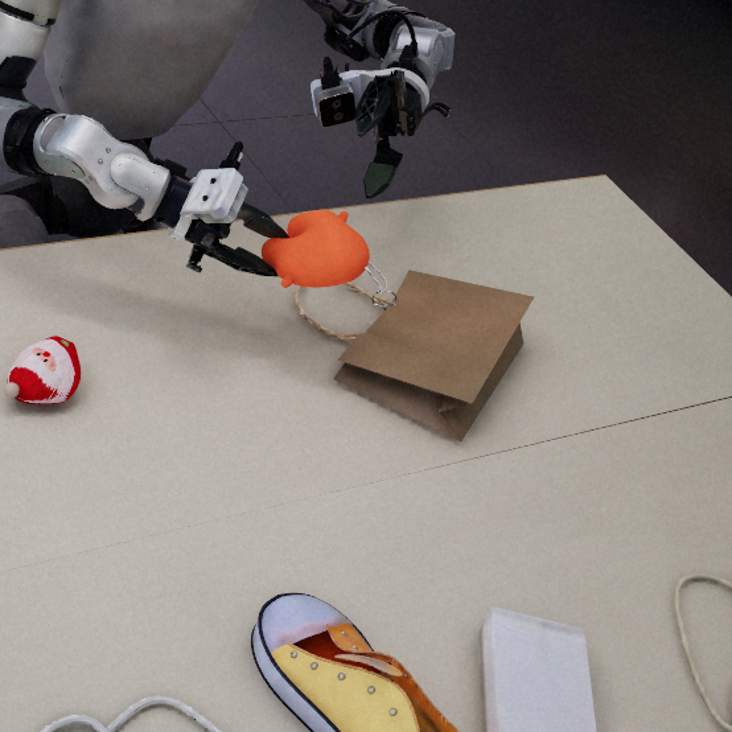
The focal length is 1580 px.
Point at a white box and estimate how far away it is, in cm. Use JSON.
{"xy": [518, 702], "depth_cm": 131.2}
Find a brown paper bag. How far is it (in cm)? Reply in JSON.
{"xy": [443, 387], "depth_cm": 158.7}
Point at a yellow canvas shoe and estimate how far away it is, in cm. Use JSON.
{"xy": [366, 719], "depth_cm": 123.9}
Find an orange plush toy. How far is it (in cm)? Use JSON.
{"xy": [321, 263], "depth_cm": 155.0}
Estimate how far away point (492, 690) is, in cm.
132.9
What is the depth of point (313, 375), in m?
1.622
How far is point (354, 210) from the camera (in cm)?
187.4
